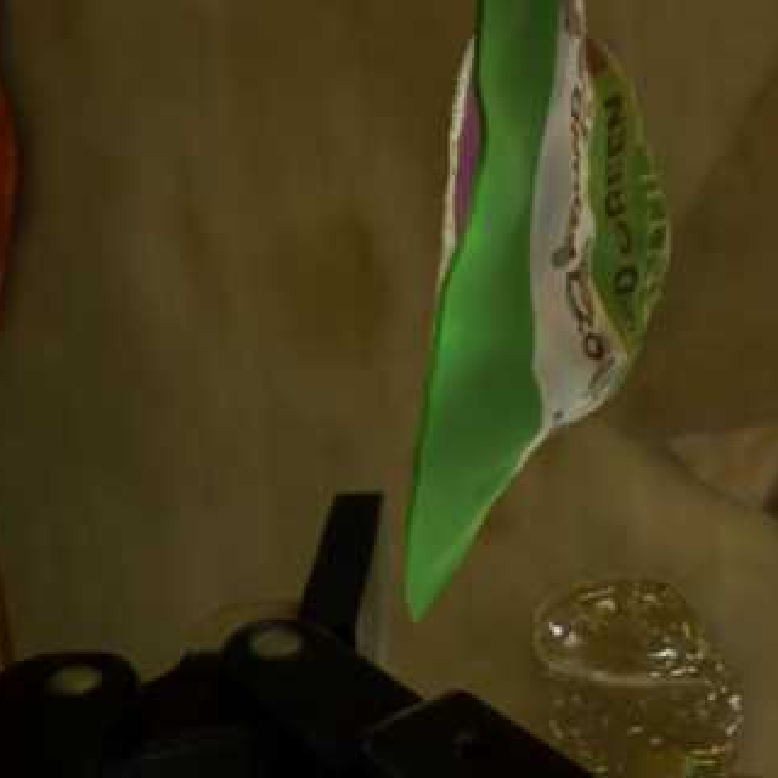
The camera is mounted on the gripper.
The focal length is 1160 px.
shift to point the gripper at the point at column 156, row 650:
Left: 15.6cm and down: 17.1cm.
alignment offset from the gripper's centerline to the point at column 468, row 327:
Left: 3.1cm and up: 2.0cm.
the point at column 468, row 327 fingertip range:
5.2cm.
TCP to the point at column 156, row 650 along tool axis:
24.6cm.
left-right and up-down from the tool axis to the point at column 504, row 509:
Left: 1.9cm and down: 10.3cm.
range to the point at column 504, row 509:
42.5cm.
